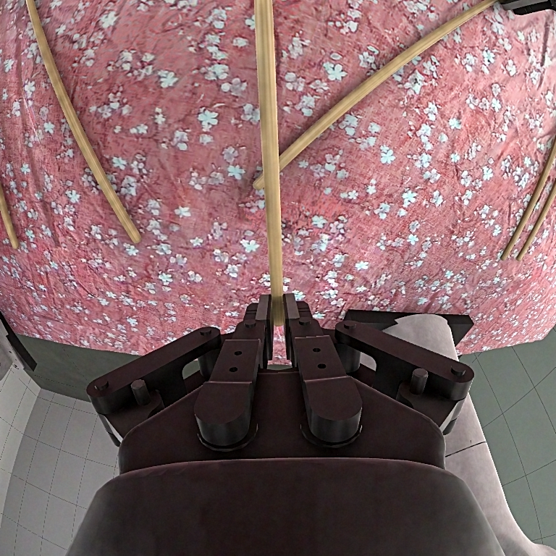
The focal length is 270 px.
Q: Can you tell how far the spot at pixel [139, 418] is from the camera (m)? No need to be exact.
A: Roughly 0.07 m.
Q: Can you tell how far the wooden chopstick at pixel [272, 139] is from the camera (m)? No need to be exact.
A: Roughly 0.10 m.
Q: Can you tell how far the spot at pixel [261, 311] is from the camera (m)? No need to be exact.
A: Roughly 0.13 m.
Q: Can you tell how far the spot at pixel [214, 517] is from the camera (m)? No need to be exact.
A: Roughly 0.02 m.
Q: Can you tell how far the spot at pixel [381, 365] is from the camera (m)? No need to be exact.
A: Roughly 0.09 m.
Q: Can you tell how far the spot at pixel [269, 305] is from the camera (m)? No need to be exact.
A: Roughly 0.14 m.
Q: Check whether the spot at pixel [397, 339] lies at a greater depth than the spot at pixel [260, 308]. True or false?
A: False
